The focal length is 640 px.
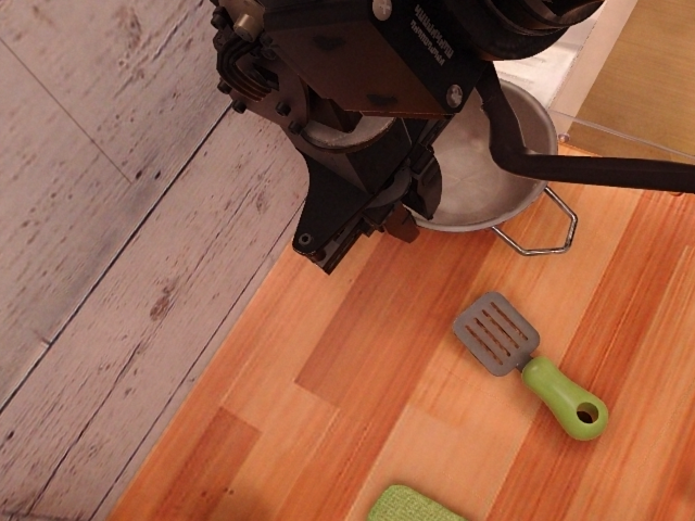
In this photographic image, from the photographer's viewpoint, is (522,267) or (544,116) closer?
(544,116)

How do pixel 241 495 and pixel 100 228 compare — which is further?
pixel 241 495

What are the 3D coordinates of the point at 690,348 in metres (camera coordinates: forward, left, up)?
(0.319, -0.171, -0.044)

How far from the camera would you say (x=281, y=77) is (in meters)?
0.180

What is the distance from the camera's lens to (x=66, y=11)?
19.5cm

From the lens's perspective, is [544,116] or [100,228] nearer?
[100,228]

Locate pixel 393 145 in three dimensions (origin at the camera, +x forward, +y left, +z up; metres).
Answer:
(0.248, -0.018, 0.044)

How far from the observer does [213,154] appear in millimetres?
287

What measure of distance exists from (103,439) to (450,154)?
23.4 cm

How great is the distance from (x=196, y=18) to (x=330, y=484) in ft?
0.738

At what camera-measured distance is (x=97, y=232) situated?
0.244 m

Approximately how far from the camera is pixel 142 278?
280 millimetres

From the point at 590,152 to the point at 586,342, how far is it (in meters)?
0.117

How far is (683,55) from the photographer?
48.5 cm

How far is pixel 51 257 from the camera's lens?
23.0 centimetres

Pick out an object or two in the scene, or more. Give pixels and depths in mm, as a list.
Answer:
- spatula (538, 378): 310 mm

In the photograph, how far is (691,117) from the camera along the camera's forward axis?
0.462m
